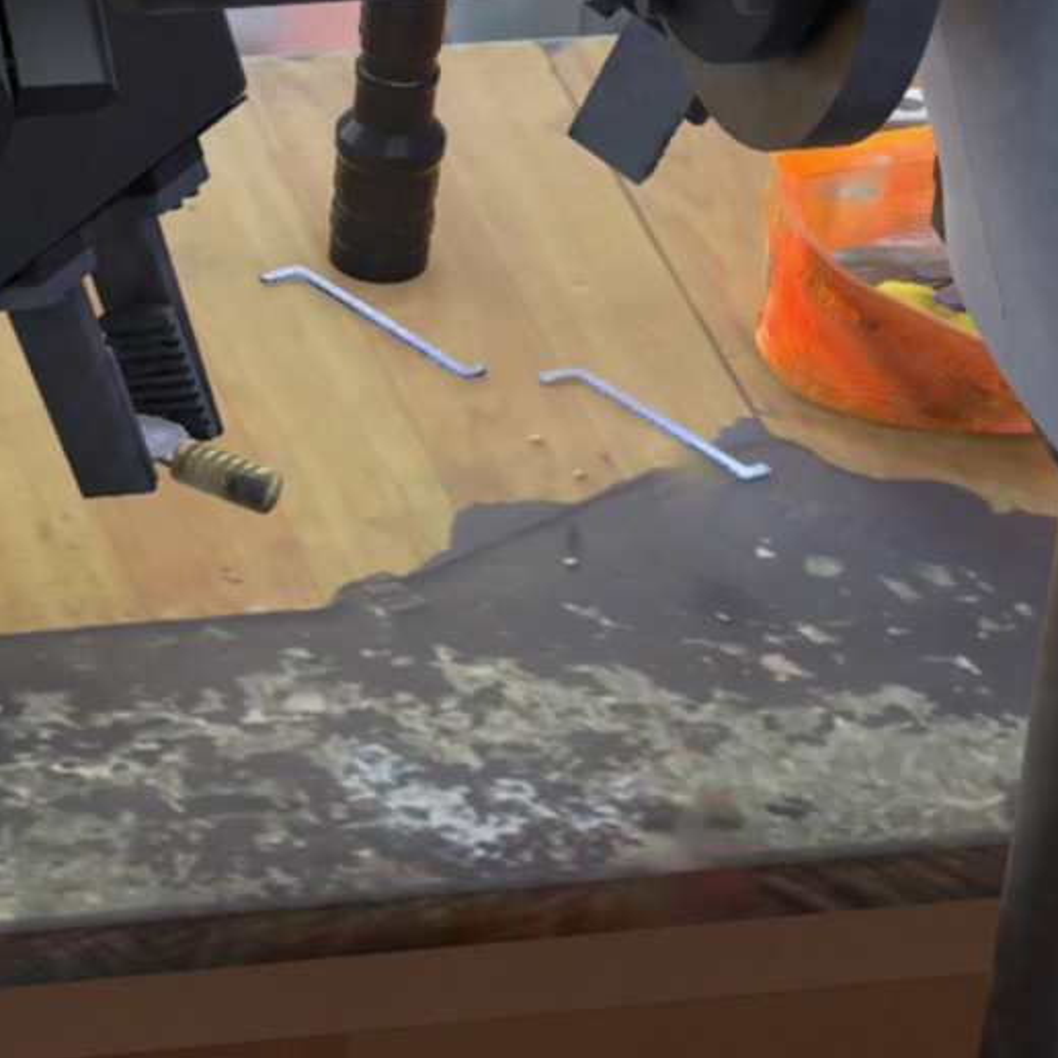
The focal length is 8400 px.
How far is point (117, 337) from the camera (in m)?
2.245
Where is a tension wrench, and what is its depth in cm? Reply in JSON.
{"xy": [733, 464], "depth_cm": 241.8}
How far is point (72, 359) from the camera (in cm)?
221.2
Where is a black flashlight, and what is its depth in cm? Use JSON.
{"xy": [413, 144], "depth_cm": 246.4}
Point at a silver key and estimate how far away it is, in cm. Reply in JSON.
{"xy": [208, 460], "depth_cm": 222.6}
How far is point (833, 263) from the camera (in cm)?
243.2
